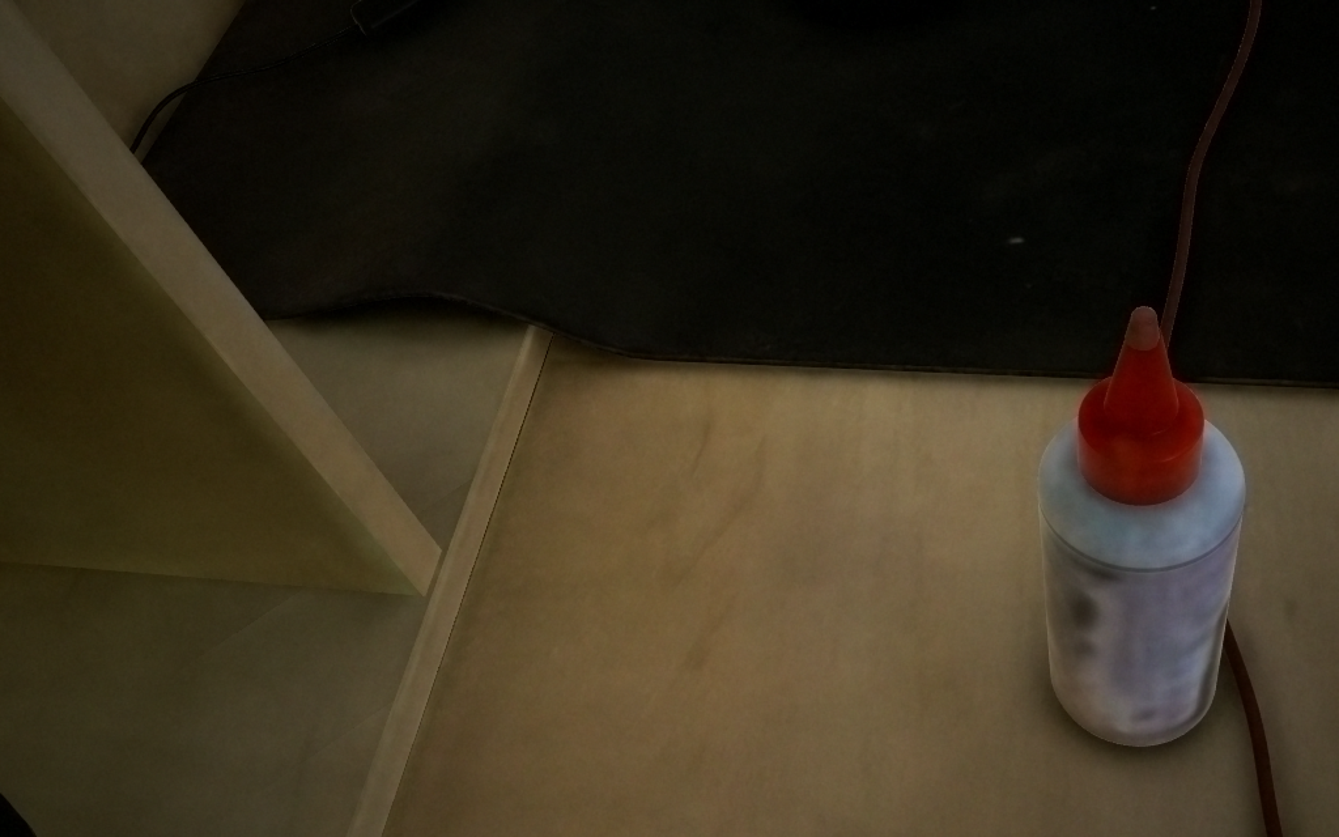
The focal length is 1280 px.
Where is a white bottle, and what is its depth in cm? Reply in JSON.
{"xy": [1152, 623], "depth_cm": 28.0}
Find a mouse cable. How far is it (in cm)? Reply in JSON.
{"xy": [1177, 275], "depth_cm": 41.6}
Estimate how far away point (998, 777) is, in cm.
34.1
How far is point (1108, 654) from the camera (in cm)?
29.7
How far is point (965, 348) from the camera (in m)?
0.43
